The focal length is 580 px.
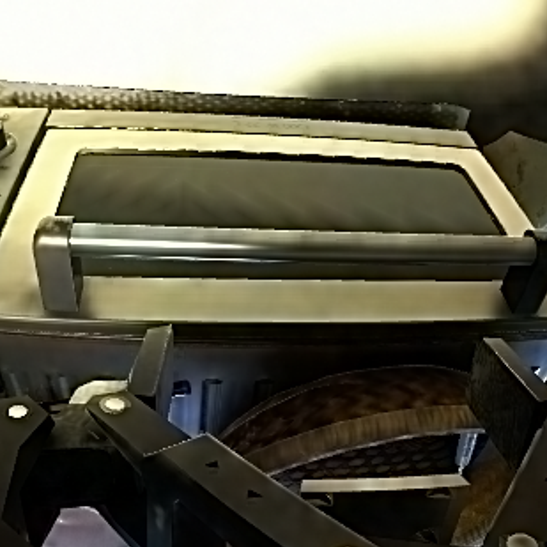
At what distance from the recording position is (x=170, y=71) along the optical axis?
0.44 m

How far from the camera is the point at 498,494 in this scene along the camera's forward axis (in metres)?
0.40

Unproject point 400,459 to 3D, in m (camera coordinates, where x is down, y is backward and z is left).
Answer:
(0.134, -0.396, -0.091)

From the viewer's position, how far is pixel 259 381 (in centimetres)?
31.2

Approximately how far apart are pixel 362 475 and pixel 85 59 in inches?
15.10

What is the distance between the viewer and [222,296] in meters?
0.29

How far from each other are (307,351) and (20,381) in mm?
158

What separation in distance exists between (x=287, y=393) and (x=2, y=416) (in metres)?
0.22

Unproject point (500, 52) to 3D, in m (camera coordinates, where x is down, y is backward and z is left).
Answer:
(-0.190, -0.459, -0.203)

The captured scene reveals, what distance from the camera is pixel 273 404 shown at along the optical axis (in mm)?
304

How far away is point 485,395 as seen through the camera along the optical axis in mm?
151

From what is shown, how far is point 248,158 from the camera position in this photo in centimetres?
40.8

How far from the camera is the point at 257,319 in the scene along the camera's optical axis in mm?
284

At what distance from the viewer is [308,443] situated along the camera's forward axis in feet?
0.88

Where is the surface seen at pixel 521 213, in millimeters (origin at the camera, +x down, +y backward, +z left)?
(-40, -388, -178)
